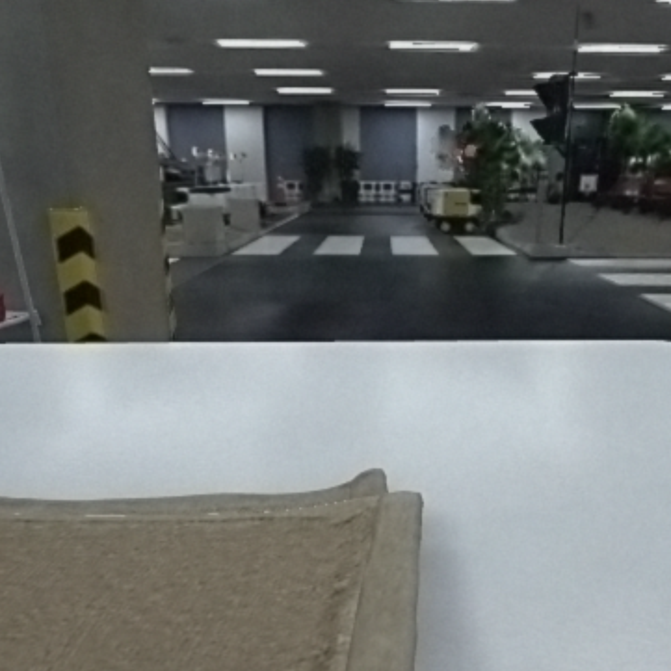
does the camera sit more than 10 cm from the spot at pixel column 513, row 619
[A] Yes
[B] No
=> A
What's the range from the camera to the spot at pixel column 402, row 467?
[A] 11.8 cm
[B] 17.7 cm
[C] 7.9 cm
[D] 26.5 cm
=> D
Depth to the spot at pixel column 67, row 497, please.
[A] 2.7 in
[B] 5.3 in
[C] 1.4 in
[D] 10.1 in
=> D
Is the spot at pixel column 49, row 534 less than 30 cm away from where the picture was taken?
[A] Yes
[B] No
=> A
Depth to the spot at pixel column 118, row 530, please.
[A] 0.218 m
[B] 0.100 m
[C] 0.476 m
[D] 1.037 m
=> A
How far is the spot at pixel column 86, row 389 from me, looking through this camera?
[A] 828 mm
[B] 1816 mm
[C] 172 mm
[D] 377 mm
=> D
